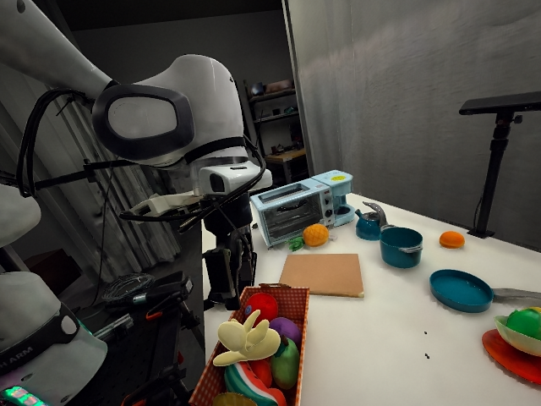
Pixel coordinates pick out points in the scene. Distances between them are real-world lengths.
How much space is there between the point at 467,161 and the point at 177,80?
1.328 m

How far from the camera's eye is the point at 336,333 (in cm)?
47.8

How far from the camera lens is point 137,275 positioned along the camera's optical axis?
76.9 centimetres

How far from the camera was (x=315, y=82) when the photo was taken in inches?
71.81

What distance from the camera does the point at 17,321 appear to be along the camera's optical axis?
32.2 cm

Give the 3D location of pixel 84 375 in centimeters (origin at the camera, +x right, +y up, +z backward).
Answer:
(-35.3, -32.7, -38.1)

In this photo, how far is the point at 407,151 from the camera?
1245 mm

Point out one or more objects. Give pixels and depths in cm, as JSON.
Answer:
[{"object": "teal kettle", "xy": [374, 231], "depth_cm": 74.9}, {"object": "light blue toaster oven", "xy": [305, 208], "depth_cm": 82.2}, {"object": "banana plush toy", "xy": [267, 343], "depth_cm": 38.6}, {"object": "light green bowl", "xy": [514, 337], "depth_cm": 35.0}, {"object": "teal frying pan", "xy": [458, 298], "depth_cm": 48.4}, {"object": "brown cutting board", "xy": [330, 272], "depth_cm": 64.0}]

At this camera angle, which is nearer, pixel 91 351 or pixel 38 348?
pixel 38 348

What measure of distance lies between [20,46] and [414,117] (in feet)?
4.872

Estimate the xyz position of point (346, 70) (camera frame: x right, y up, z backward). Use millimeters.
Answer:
(560, 978, -1488)

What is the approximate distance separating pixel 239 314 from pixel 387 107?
141.8cm

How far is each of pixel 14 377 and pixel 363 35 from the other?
190.3cm

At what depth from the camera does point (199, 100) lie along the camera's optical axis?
248 millimetres

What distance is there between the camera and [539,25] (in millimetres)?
711

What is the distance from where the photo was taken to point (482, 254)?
0.587 metres

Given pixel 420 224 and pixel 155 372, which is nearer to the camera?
pixel 155 372

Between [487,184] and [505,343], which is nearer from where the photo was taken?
[505,343]
